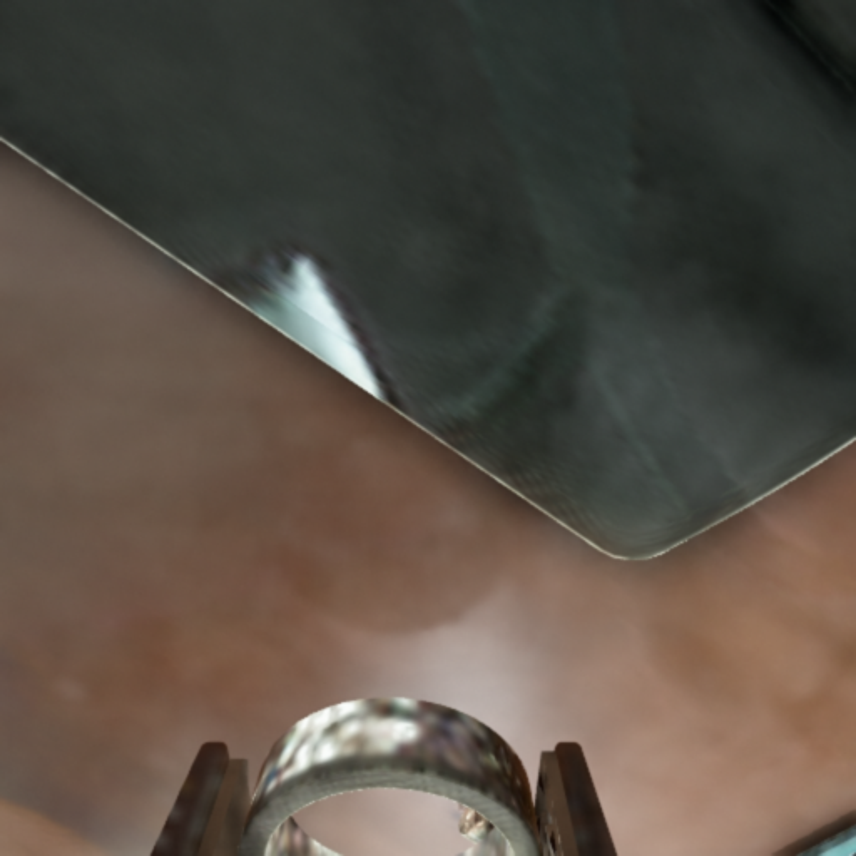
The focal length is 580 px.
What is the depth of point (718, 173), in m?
0.07
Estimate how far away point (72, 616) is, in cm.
12.0
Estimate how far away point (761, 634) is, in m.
0.12
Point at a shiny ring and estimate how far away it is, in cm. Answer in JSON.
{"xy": [412, 746], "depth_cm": 8.0}
